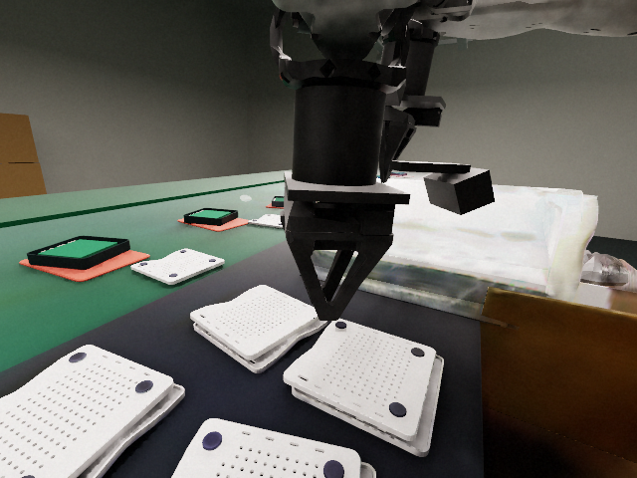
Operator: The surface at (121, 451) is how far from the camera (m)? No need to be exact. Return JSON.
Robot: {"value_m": 0.17}
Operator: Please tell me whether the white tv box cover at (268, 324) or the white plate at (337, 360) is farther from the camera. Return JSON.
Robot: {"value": "white tv box cover"}
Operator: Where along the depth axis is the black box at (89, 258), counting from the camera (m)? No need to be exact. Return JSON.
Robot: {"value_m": 0.44}
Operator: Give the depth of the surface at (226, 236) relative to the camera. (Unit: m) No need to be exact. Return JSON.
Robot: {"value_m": 0.65}
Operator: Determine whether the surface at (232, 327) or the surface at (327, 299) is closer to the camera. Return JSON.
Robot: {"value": "surface at (327, 299)"}
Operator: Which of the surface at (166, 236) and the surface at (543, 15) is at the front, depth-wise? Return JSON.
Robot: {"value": "surface at (543, 15)"}
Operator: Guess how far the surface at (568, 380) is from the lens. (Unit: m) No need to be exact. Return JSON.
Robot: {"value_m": 0.34}
